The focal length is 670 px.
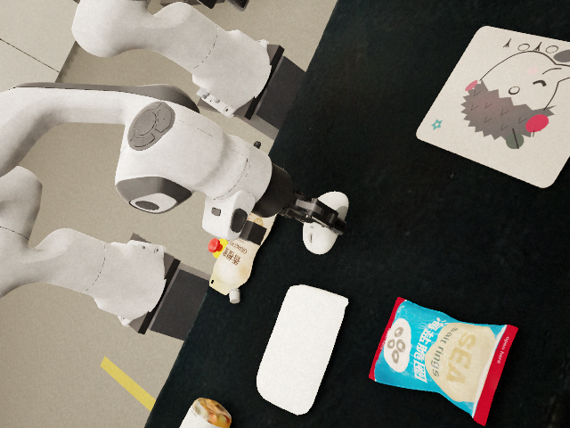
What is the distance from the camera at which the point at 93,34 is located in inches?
47.09

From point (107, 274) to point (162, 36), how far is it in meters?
0.47

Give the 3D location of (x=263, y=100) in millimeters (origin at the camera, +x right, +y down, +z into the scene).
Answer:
(-46, -240, 1413)

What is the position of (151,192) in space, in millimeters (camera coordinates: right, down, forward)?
(-170, -28, 852)

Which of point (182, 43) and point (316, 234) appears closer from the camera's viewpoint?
point (316, 234)

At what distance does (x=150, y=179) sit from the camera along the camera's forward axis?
2.774 ft

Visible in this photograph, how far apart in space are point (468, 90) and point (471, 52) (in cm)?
7.1

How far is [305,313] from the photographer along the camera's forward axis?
3.508 ft

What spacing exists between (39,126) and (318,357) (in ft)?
1.71

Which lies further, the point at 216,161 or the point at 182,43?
the point at 182,43

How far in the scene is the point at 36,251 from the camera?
1221mm

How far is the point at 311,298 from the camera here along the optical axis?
1072 mm

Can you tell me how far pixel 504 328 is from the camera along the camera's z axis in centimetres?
83.2

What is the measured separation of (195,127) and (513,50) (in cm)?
50.7

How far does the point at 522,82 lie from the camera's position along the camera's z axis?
37.99 inches

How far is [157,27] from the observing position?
1.25m

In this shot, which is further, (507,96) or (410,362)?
(507,96)
